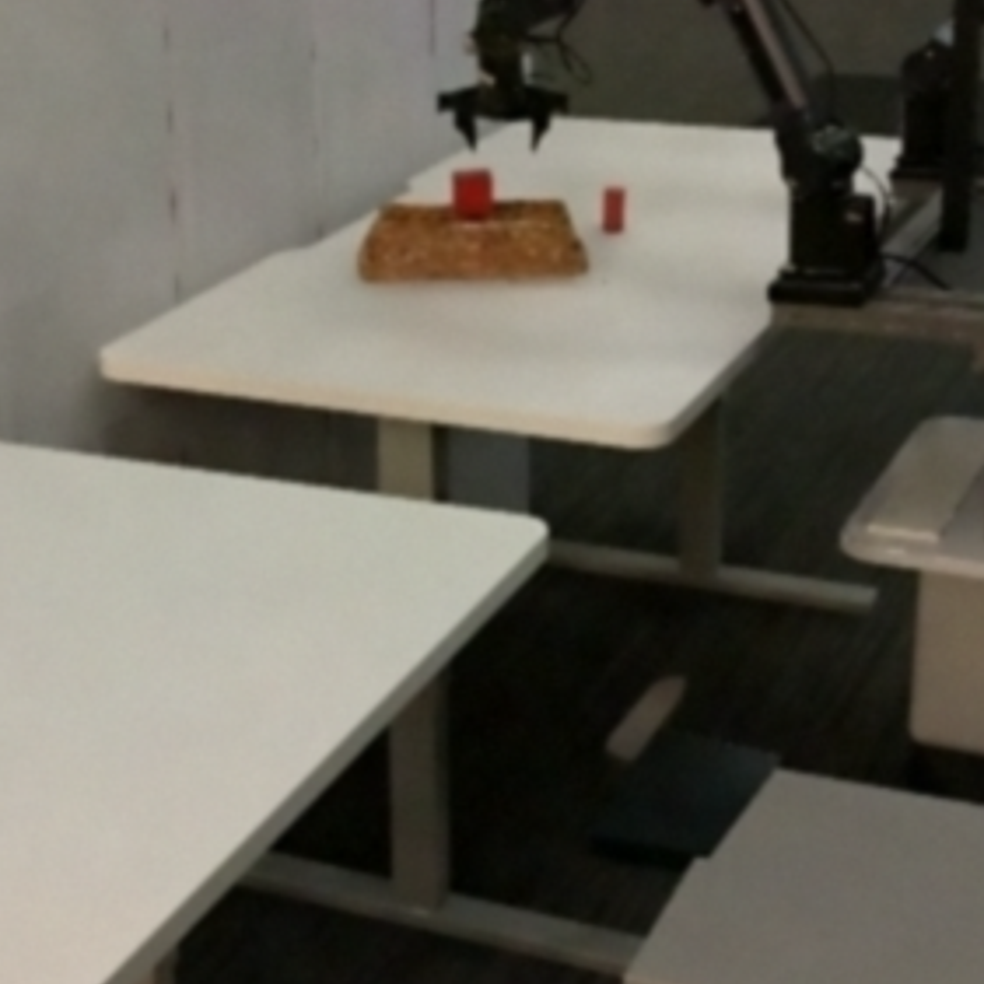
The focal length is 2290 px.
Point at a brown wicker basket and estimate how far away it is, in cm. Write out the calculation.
Location: (548, 222)
Edges: (361, 244), (577, 237)
Size in pixels = sqrt((577 - 361)^2 + (244 - 237)^2) = 216 px
Physical size ≈ 27.6 cm
Distance = focal length * physical size / size in pixels = 2290 * 27.6 / 216 = 292.6 cm
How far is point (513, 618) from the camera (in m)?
3.75
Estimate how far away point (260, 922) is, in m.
2.91
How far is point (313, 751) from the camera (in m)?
1.71
